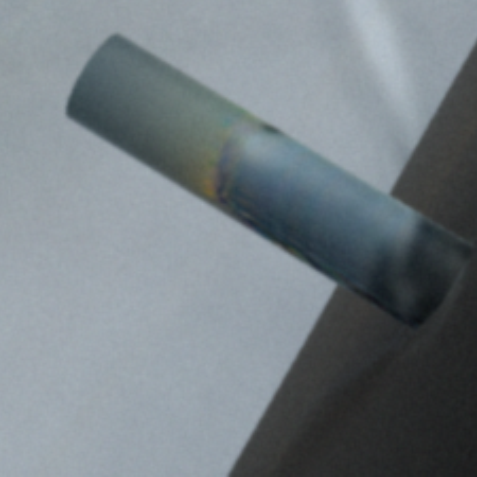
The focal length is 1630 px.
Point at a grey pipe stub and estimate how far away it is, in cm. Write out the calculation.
Pixel: (259, 157)
Opposite edges: (82, 71), (450, 292)
Apparent span = sqrt((450 - 82)^2 + (292 - 71)^2) = 429 px
True span: about 8.8 cm
Distance = focal length * true span / apparent span = 1630 * 8.8 / 429 = 33.4 cm
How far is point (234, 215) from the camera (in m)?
0.337
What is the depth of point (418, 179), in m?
0.475
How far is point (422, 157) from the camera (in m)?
0.499
